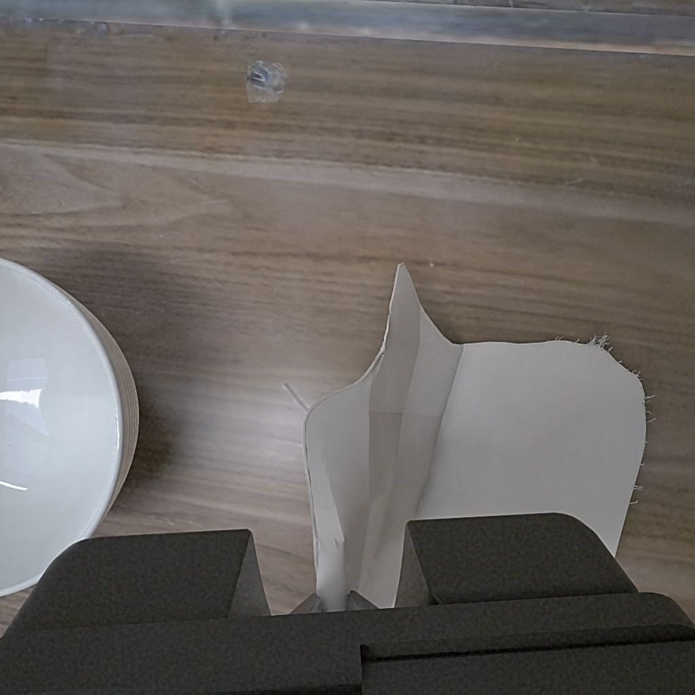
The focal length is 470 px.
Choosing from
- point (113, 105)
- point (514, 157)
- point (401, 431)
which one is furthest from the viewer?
point (113, 105)

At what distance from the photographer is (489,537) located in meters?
0.048

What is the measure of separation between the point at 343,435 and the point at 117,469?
0.090 meters

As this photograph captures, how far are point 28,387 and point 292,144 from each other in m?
0.187

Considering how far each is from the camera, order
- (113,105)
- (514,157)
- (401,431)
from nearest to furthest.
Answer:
(401,431) < (514,157) < (113,105)

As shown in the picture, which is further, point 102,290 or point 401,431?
point 102,290

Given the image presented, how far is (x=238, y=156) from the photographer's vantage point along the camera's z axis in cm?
24.3

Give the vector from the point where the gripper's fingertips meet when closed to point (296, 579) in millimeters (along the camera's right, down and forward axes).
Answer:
(-22, 39, 95)

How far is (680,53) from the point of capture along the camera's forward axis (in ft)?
0.722

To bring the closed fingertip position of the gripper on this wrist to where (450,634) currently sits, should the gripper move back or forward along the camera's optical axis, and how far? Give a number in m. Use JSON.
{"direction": "back", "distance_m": 0.111}

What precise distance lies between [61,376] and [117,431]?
0.289 feet

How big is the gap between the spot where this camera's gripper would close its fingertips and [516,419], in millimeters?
126

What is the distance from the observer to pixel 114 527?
0.830 ft

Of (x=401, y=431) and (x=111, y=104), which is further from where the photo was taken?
(x=111, y=104)

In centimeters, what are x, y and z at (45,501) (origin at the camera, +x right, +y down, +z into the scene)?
(-15.0, 7.7, 23.2)

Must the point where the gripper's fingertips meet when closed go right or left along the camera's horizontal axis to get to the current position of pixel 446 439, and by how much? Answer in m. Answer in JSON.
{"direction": "right", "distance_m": 0.053}

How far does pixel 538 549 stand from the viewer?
0.046 metres

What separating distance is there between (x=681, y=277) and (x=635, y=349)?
40mm

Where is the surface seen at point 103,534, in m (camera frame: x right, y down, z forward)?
(-0.132, 0.101, 0.254)

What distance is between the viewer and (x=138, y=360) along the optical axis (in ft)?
0.821

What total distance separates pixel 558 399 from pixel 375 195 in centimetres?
13.4

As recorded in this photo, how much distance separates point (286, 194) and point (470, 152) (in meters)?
0.094

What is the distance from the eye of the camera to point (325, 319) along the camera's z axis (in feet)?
0.785

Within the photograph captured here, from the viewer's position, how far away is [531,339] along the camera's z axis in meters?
0.229

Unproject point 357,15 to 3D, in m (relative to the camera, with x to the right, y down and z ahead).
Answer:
(0.005, -0.167, 0.235)

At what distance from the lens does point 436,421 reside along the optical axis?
22.7cm
